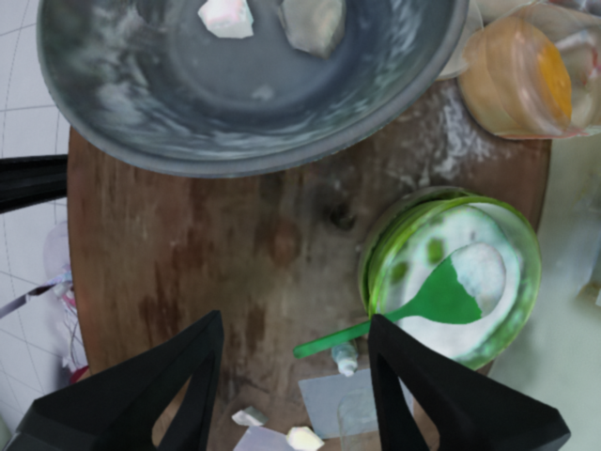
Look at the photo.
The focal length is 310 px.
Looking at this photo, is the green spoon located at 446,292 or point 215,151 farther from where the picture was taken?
green spoon located at 446,292
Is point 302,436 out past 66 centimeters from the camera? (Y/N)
N
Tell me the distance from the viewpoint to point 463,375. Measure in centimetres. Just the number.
5.8
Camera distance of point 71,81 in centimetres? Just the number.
10.8
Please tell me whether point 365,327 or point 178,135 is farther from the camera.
point 365,327
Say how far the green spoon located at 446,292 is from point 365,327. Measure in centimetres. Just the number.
7.9
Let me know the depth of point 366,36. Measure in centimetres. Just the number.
17.1
